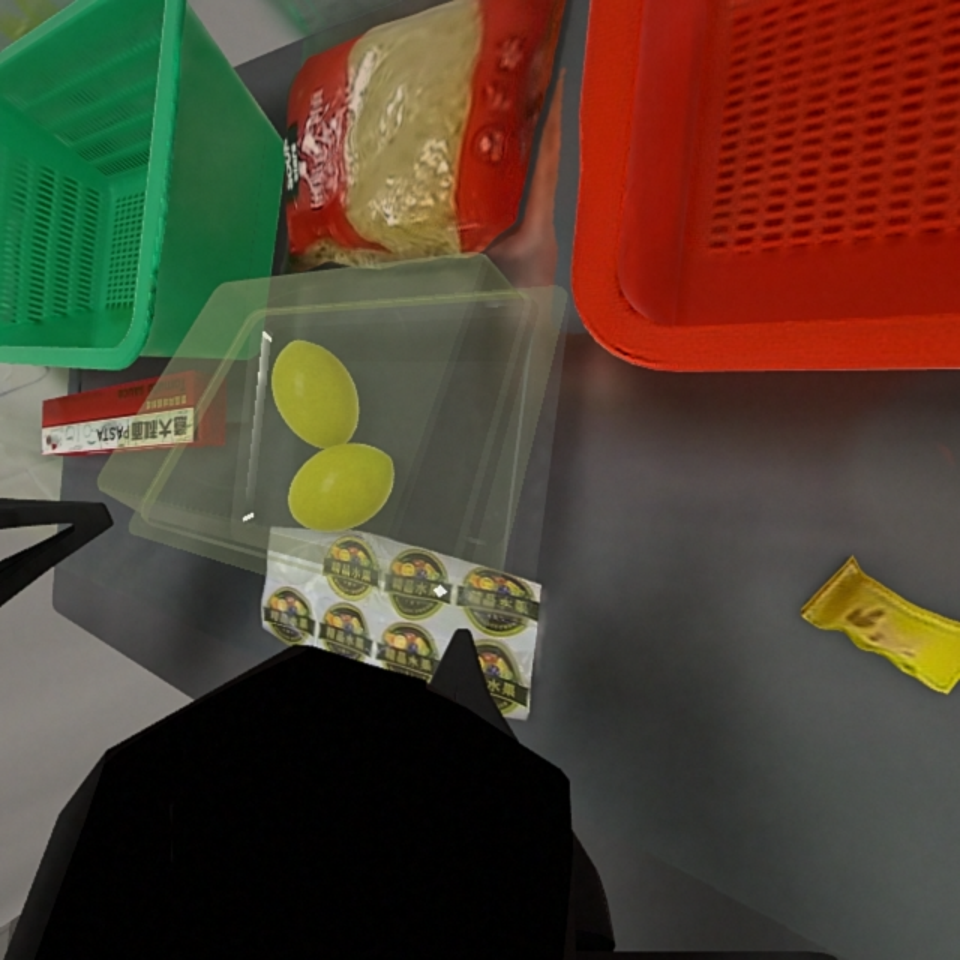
Is the clear plastic box seen at (320,401) on the left or right of the gripper as seen in the photo?
Answer: left
How far is the yellow candy packet seen at (915,632) from the end of the gripper fingers? In metres, please. Just the number.
Answer: 0.195
How far should the end effector advance along its axis to be level with the clear plastic box seen at (320,401)? In metres, please. Just the number.
Answer: 0.064
Can you tell which is nearer the fingertips, the point at (456,9) or the point at (695,219)?
Answer: point at (695,219)
